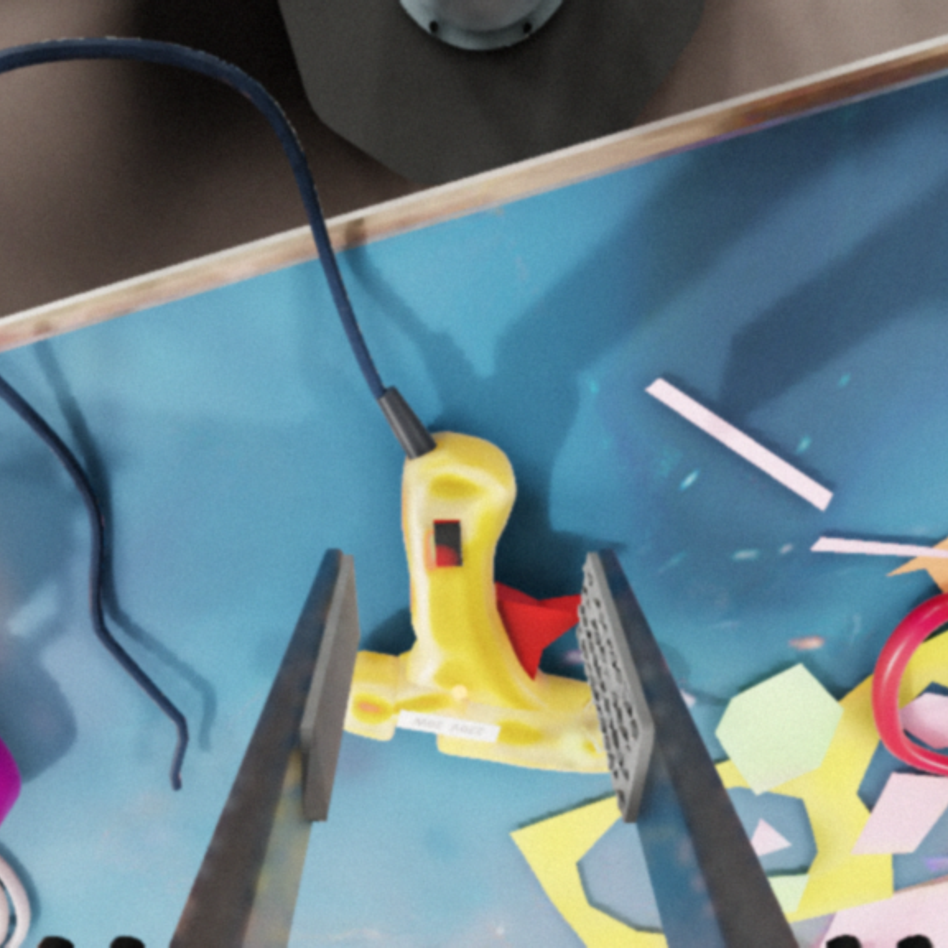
- shift to point the jaws at the green paper scrap at (794,705): right 11.5 centimeters, then down 8.2 centimeters
- shift to point the jaws at the scissors at (892,667): right 13.8 centimeters, then down 5.8 centimeters
- shift to point the jaws at the paper cutout at (920,799): right 17.7 centimeters, then down 13.3 centimeters
- shift to point the jaws at the yellow glue gun at (451,517): left 0.4 centimeters, then up 0.8 centimeters
- shift to point the jaws at the spot at pixel (486,614): right 0.6 centimeters, then down 2.6 centimeters
- shift to point the jaws at the spot at pixel (912,920): right 20.3 centimeters, then down 21.9 centimeters
- forward TCP travel left to the green paper scrap at (794,705): 4.2 centimeters
